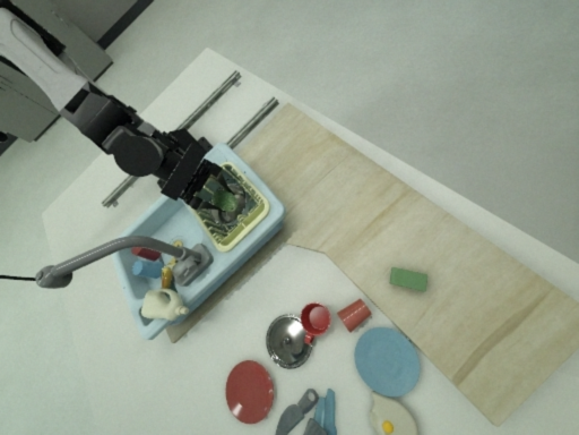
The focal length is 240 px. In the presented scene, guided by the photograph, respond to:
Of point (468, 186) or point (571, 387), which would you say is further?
point (468, 186)

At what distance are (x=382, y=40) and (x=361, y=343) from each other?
1.87m

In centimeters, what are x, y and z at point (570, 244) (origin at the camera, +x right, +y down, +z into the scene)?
(111.0, 10.5, 96.3)

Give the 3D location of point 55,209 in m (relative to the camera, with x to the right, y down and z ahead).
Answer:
(-0.871, -0.032, 0.910)

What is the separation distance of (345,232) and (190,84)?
79.3 cm

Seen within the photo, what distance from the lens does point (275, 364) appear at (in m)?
0.48

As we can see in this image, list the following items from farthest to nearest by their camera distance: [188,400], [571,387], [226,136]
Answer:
1. [226,136]
2. [188,400]
3. [571,387]

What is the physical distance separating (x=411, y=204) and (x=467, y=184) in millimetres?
909

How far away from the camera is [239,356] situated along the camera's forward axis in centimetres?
51.3

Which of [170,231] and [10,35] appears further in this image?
[170,231]

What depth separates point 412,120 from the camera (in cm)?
135.1

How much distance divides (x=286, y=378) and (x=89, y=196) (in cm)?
89.4

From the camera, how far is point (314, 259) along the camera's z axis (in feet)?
1.73

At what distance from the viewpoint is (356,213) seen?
0.52m

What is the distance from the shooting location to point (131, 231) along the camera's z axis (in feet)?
1.97

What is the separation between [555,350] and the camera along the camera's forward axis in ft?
1.16

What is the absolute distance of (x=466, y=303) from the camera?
407mm
